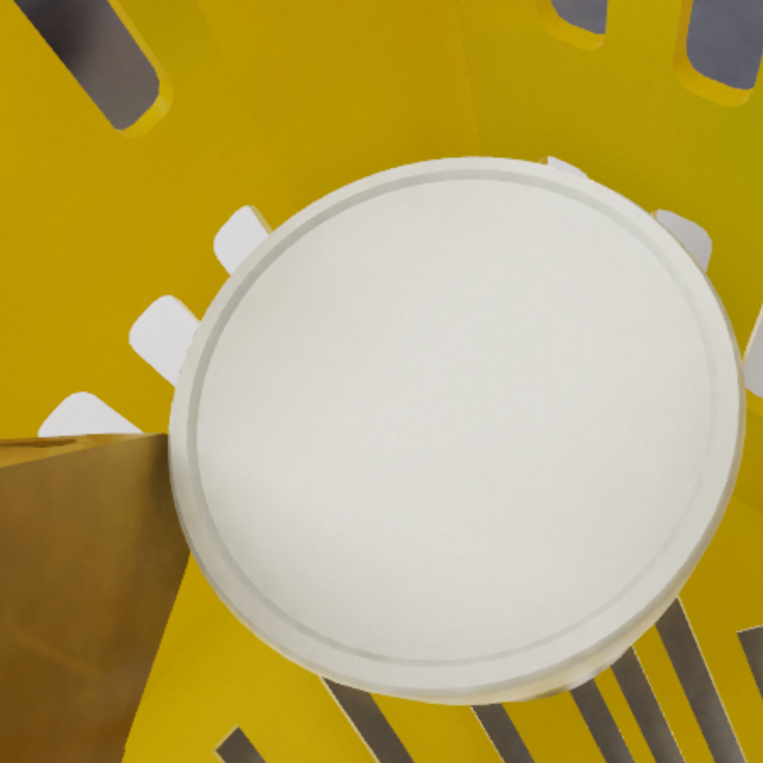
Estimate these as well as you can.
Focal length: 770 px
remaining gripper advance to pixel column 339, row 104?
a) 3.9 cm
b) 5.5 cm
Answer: a
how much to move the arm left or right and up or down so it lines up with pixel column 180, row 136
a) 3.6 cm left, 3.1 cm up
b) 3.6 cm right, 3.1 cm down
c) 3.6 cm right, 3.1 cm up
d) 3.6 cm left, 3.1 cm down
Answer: a
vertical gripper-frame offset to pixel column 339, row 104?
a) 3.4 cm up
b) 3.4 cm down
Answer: a
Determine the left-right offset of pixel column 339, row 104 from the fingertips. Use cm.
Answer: 1.9 cm left
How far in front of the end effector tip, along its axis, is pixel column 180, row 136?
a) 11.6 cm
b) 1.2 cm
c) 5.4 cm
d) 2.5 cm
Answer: d
